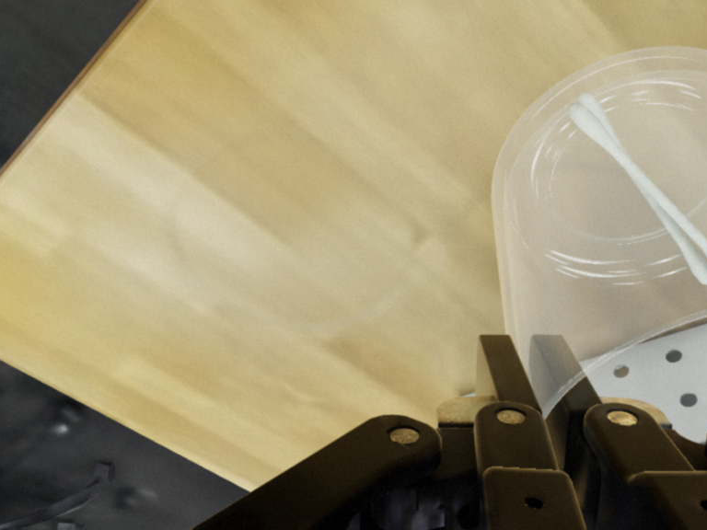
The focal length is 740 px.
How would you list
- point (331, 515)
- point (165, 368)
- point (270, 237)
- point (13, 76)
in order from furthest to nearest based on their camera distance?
1. point (13, 76)
2. point (165, 368)
3. point (270, 237)
4. point (331, 515)

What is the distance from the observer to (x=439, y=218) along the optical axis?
32.3 centimetres

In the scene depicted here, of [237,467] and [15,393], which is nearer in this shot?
[237,467]

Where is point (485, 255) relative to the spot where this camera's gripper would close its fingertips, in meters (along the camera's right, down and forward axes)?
(0.022, -0.030, 0.166)

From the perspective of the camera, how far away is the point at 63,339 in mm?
393

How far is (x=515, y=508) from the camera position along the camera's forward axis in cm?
9.2

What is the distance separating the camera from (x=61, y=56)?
3.620 feet

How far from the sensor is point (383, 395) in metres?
0.409

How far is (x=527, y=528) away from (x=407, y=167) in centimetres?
22.9

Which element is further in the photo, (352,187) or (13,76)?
(13,76)

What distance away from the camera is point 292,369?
39.9cm

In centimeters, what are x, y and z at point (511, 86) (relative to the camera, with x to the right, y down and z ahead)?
(5.9, -6.7, 27.8)

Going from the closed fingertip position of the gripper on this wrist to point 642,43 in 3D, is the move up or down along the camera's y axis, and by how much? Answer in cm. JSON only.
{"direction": "up", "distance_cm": 10.4}

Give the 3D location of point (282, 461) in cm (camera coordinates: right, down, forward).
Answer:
(-4.4, 12.1, 45.9)

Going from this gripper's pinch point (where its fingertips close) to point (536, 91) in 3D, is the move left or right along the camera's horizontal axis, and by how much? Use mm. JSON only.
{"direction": "right", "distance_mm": 31}

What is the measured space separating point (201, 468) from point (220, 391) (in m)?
1.518

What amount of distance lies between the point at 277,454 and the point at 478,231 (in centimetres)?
20.9

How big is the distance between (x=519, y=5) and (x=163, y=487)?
185.8cm

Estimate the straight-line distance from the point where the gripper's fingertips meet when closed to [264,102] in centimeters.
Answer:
16.6

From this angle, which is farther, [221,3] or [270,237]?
[270,237]

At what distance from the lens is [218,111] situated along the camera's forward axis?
0.294 metres

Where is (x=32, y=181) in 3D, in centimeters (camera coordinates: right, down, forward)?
(-13.9, -3.6, 32.3)

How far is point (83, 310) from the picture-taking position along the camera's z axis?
377 mm

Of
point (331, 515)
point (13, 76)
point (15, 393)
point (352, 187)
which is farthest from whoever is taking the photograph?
point (15, 393)

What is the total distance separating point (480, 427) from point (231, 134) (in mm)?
210

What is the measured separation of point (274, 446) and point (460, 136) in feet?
0.789

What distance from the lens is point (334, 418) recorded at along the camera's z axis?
0.426 m
